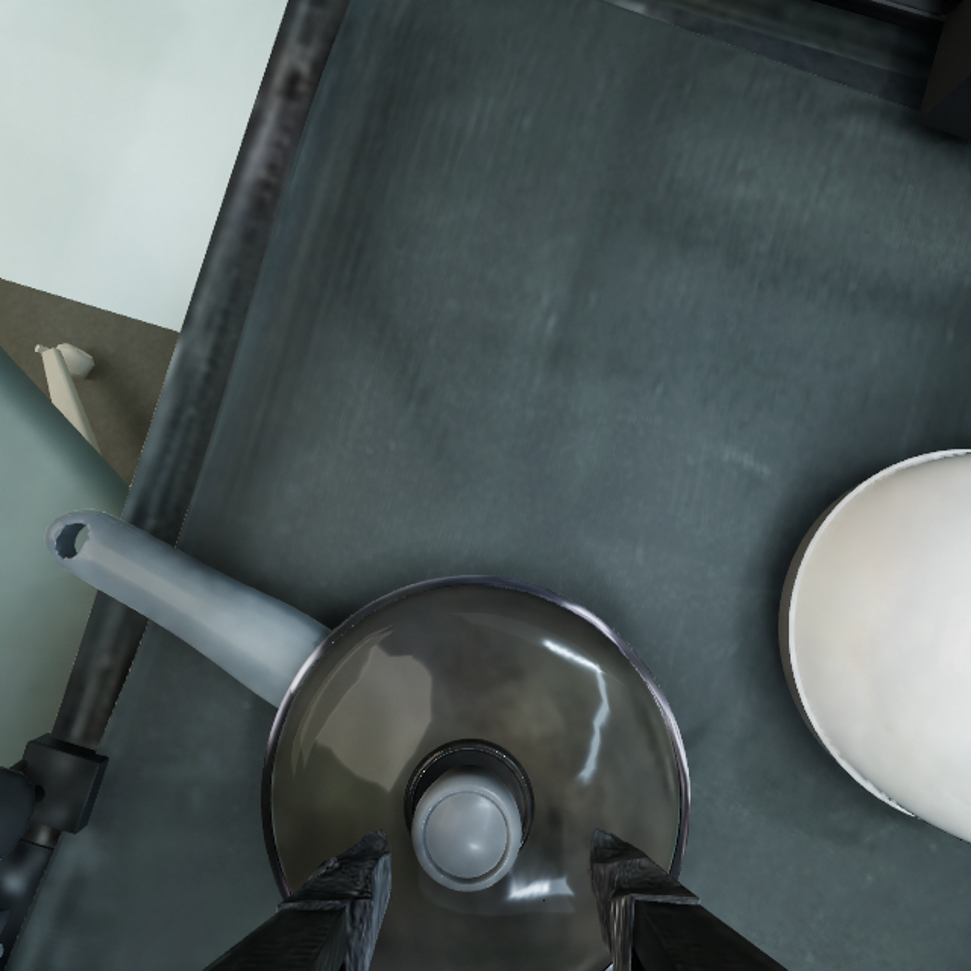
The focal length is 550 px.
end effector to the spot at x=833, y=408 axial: 9 centimetres.
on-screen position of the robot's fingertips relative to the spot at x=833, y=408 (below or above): Below.
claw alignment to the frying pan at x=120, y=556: 11 centimetres left, 5 centimetres up.
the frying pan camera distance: 16 centimetres.
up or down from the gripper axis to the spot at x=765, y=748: Down.
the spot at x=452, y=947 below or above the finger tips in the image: Below.
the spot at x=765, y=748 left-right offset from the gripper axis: 10 centimetres right.
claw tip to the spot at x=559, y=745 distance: 3 centimetres.
